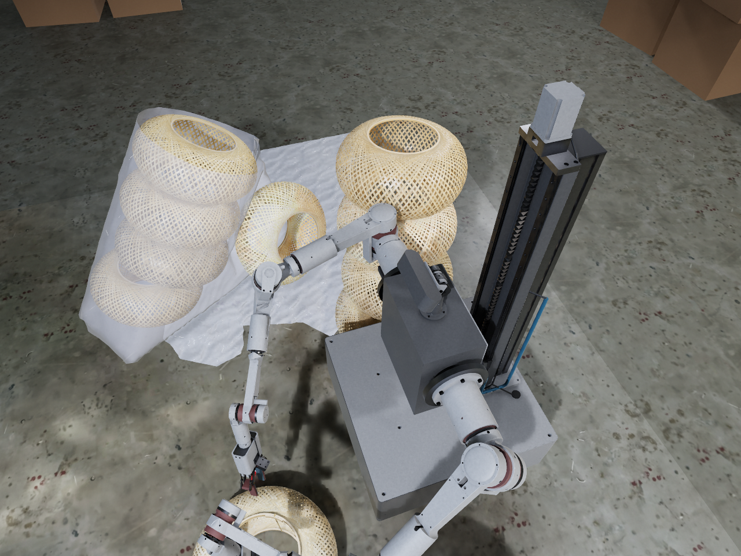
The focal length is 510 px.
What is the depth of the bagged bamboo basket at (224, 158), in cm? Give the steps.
Real size ≈ 42.8 cm
Edge pixels: (145, 121), (256, 165)
Size in the image = √((256 − 145)² + (165 − 121)²) = 119 px
Depth = focal length × real size / size in the image = 510 × 42.8 / 119 = 183.4 cm
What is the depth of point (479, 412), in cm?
114.0
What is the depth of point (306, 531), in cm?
152.8
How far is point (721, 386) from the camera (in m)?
2.051
